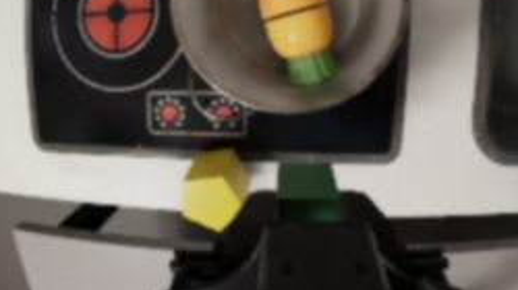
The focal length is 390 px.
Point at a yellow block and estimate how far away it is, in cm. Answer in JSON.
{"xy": [208, 201], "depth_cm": 22.3}
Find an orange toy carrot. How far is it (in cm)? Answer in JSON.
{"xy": [299, 38], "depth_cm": 19.8}
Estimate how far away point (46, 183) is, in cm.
26.8
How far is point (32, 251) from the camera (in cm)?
42.0
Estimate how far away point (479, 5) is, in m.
0.231
